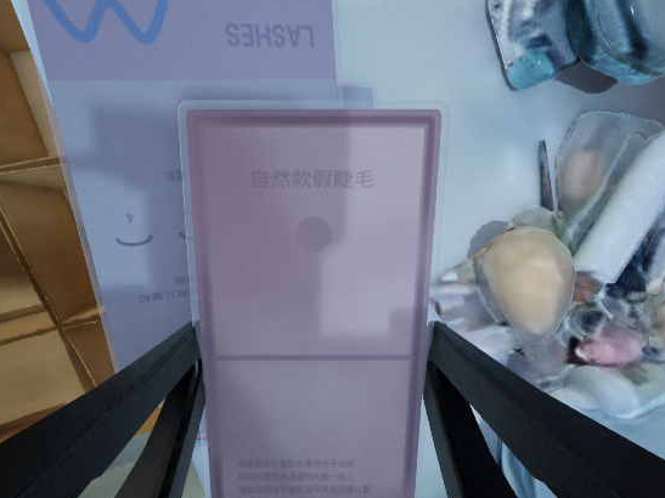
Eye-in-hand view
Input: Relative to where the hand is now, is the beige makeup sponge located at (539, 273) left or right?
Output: Right.
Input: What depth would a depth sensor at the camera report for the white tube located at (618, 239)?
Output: 0.163 meters.
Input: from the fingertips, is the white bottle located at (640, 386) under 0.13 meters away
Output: No.
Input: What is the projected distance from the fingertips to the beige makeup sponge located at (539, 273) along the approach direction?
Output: 0.054 meters.
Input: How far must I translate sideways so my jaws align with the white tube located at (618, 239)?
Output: Right by 0.177 meters.
